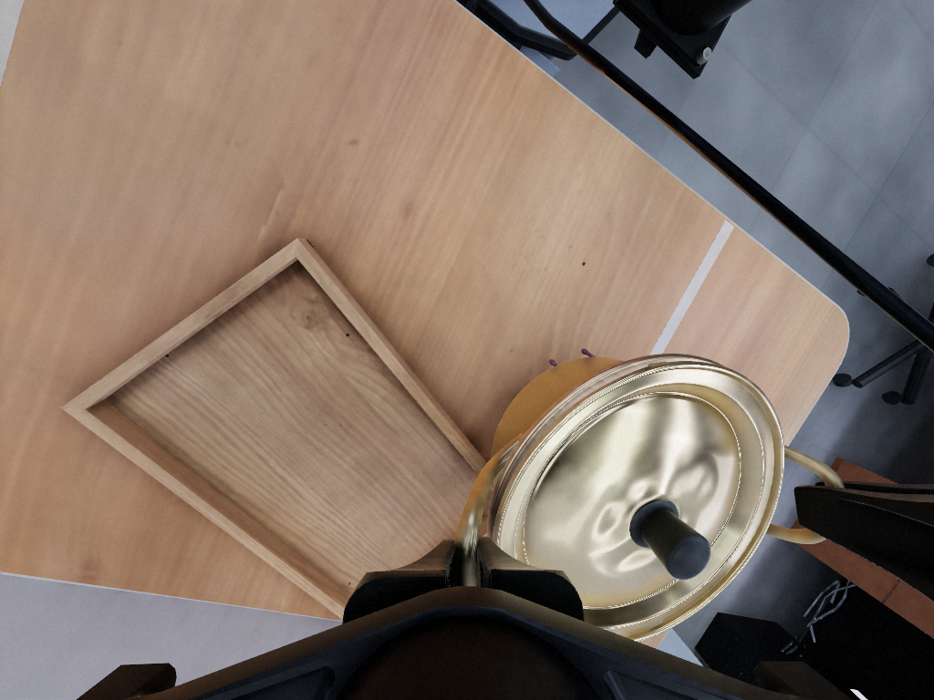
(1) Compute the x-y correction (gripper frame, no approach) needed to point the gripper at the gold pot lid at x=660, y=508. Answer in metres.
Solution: 0.096 metres to the right, then 0.020 metres up
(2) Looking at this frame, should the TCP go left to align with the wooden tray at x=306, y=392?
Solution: yep
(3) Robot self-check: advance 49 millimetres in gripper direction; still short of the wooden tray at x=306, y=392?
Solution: yep
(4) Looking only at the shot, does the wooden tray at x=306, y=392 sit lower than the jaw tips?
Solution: nope
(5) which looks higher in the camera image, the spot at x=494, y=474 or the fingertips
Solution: the spot at x=494, y=474
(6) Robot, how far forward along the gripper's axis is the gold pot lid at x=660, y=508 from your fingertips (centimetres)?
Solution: 1.7 centimetres
